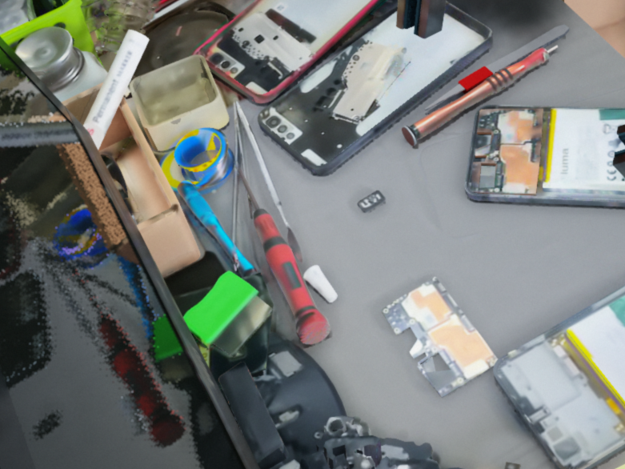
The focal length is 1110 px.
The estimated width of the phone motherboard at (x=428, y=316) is 1.5 in.
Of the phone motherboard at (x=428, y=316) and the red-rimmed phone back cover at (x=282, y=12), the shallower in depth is the phone motherboard.
